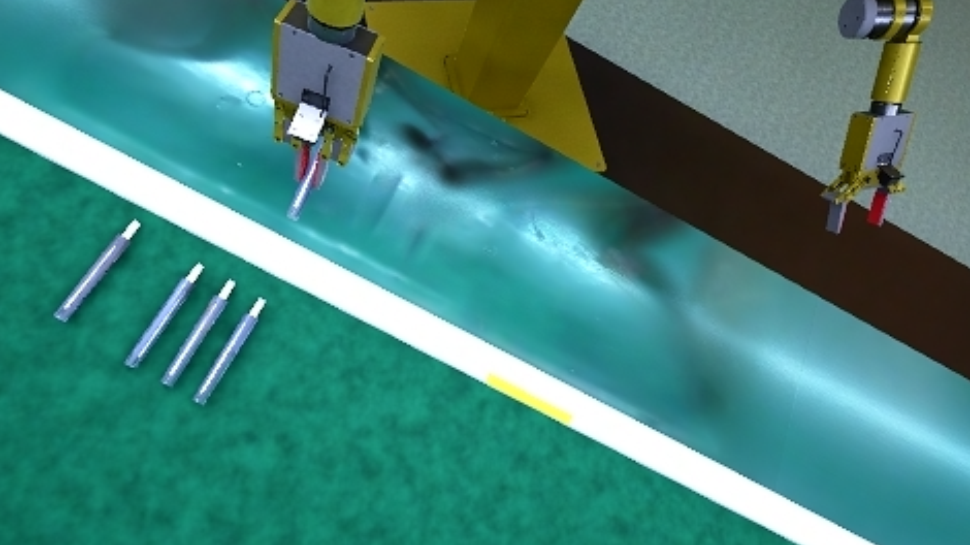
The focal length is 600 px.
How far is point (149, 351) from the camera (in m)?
0.680
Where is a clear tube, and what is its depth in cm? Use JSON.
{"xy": [186, 287], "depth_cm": 69.7}
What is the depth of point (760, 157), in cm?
195.8
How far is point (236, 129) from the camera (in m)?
0.780
